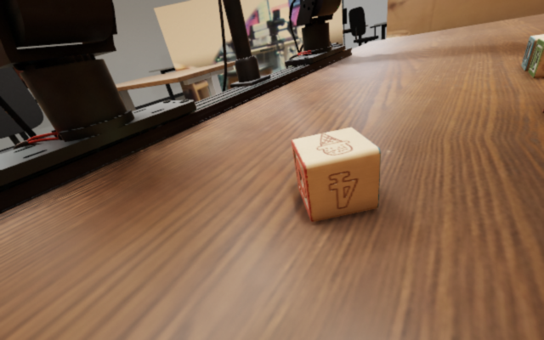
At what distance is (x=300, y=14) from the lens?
0.517 metres

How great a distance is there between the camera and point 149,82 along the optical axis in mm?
1445

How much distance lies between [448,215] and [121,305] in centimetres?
13.0

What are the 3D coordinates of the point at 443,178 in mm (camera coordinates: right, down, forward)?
(84, 4, 117)

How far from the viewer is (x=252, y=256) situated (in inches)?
3.75

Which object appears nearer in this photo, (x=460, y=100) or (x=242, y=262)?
(x=242, y=262)

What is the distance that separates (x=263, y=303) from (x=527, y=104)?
23.1 centimetres

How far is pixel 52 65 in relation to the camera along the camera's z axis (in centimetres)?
19.1

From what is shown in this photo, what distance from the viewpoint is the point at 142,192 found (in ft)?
0.532

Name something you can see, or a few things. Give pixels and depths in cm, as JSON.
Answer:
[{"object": "toy block", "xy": [344, 156], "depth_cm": 9.1}]

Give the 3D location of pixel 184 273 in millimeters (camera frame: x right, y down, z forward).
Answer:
(-35, 41, 94)

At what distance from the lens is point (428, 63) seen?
36.9 cm

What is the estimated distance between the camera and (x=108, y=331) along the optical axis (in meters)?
0.078

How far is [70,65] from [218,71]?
62.81 inches

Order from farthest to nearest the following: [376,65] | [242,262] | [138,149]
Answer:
[376,65], [138,149], [242,262]

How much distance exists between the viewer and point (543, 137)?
13.2cm

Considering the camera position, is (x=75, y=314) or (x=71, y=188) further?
(x=71, y=188)

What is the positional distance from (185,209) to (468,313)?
0.125m
